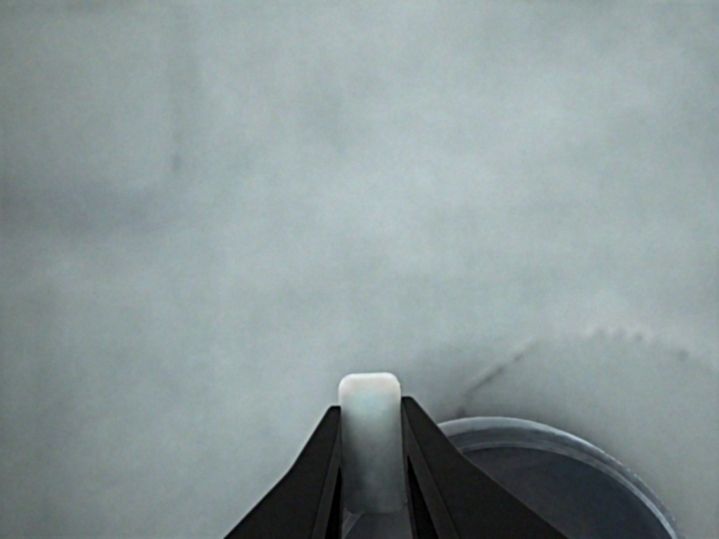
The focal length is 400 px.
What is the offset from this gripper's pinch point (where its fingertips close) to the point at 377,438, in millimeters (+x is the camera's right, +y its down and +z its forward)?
(2, 4, -3)

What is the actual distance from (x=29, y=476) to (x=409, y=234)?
0.661ft

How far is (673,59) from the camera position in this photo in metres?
0.17

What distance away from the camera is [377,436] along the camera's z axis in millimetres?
108

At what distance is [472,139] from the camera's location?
17.4cm

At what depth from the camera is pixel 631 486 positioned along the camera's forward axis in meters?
0.14

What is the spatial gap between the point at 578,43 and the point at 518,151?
5.4 centimetres

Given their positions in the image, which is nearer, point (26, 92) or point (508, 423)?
point (508, 423)

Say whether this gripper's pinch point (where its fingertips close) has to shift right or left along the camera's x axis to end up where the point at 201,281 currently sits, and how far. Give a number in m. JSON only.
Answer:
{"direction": "left", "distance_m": 0.073}

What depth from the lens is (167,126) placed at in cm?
17.5

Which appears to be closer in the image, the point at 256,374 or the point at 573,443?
the point at 573,443

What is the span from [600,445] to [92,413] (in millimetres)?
227

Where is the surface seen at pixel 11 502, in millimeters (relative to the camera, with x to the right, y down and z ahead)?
(-156, 104, 178)

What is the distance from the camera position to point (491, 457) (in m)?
0.17

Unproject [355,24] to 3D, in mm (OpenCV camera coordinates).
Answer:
(-2, -107, 174)

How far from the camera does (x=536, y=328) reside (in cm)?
17.5

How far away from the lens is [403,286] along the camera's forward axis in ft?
0.58

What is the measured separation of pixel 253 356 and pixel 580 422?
148 mm

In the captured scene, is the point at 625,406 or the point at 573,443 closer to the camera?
the point at 573,443

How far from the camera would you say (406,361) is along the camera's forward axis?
176mm

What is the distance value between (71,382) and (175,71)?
0.14m

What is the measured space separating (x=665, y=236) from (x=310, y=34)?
179 millimetres

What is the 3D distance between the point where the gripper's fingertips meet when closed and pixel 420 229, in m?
0.09

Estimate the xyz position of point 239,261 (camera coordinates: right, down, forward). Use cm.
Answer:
(-5.3, -0.4, 17.6)

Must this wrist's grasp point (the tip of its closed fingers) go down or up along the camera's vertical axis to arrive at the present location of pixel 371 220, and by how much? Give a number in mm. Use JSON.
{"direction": "up", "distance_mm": 63}
